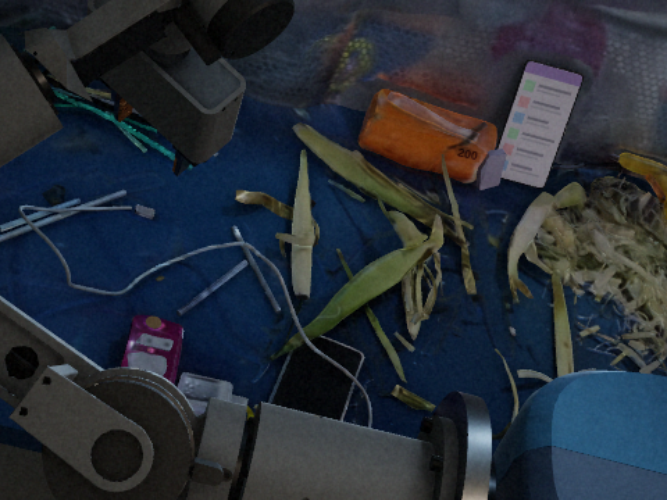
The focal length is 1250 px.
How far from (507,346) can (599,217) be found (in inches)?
11.43

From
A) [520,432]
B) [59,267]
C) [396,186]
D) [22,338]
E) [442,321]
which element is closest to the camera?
[520,432]

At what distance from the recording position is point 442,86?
1.653 meters

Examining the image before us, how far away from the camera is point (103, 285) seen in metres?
1.375

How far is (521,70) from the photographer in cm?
162.5

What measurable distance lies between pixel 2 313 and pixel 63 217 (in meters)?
0.595

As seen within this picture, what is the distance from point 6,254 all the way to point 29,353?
1.708ft

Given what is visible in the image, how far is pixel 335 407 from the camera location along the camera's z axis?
1.326 m

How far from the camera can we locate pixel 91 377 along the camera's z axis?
2.533 feet

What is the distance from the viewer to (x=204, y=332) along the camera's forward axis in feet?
4.481

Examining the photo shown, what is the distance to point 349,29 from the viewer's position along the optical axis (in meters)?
1.595

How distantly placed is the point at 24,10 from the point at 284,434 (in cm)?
101.3

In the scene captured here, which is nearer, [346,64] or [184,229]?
[184,229]

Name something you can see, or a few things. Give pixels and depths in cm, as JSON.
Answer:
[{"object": "phone", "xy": [542, 120], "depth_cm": 163.2}, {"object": "orange rounded block", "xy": [399, 125], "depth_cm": 158.7}, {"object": "pale leaf strip", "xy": [560, 315], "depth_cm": 150.4}, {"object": "split pale leaf stalk", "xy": [410, 293], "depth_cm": 146.7}]

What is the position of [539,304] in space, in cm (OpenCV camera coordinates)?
(25.2, 6.7, 152.4)

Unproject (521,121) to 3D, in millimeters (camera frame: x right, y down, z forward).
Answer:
(246, -168, 1633)

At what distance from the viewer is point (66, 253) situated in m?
1.393

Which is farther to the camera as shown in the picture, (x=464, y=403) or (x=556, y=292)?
(x=556, y=292)
